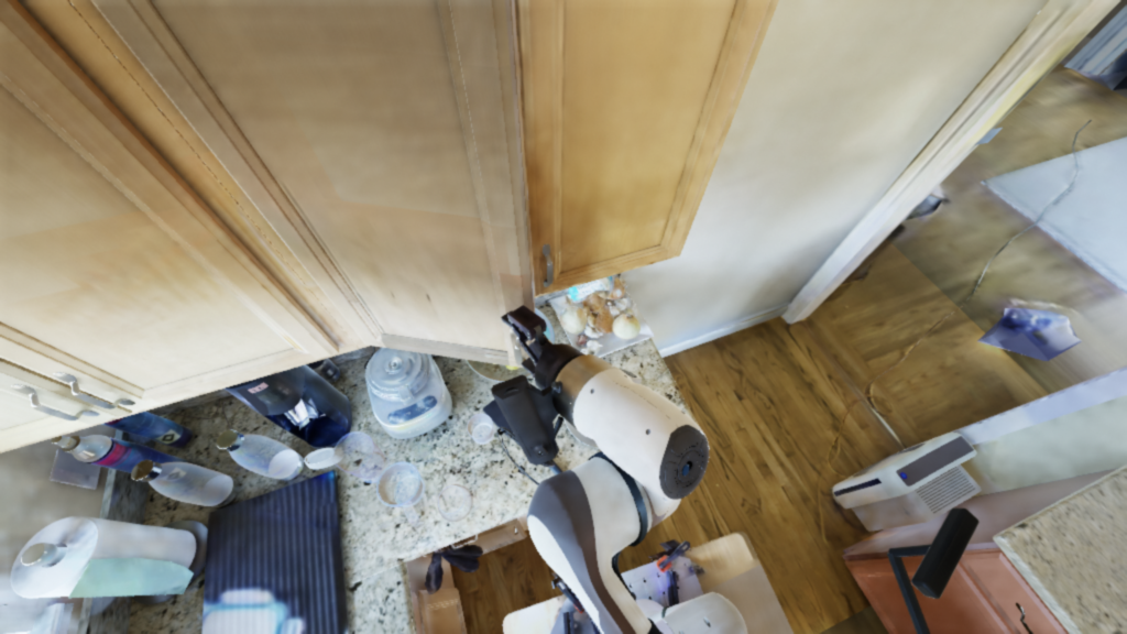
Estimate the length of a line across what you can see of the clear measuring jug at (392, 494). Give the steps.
Actual size: about 11.8 cm
Endpoints: (376, 494), (423, 494)
Apparent size = 423 - 376 = 47 px
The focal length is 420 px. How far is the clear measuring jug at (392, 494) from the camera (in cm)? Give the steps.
Distance from the camera = focal length * actual size / apparent size = 420 * 11.8 / 47 = 105.4 cm
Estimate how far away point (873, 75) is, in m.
1.20
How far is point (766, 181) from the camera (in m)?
1.43
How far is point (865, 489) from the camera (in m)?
1.79
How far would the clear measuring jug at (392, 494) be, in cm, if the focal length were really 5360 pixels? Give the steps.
Distance from the camera = focal length * actual size / apparent size = 5360 * 11.8 / 47 = 1345.7 cm
